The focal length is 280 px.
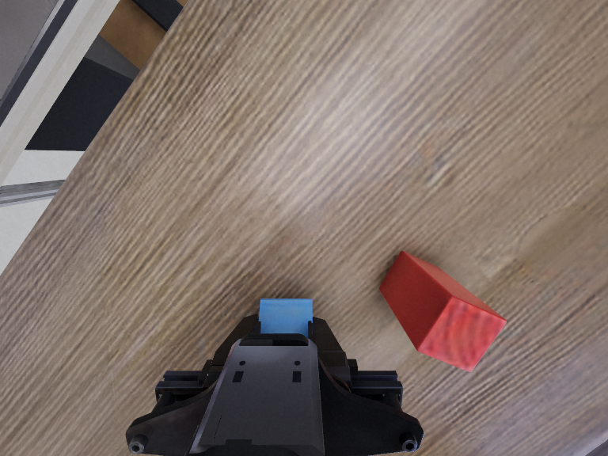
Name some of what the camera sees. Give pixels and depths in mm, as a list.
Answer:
- red block (461, 317): 117 mm

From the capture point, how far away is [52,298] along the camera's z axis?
0.173 metres

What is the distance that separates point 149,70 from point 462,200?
0.185 meters

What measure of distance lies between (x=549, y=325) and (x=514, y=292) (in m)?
0.038

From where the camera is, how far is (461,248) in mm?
173

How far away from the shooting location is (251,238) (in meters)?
0.167

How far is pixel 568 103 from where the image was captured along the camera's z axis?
0.153 metres

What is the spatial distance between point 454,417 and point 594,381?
0.102 meters

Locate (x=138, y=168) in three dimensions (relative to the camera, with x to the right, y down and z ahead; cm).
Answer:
(-9.1, -3.3, 15.5)

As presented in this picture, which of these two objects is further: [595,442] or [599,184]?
[595,442]

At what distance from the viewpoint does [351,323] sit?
0.602ft

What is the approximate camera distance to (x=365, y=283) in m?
0.177

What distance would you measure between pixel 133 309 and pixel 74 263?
4.3cm

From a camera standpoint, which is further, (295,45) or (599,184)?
(599,184)

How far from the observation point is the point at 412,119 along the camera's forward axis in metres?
0.153

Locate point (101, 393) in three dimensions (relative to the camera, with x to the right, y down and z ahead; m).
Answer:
(-0.138, 0.112, 0.191)

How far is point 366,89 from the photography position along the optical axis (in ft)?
0.488
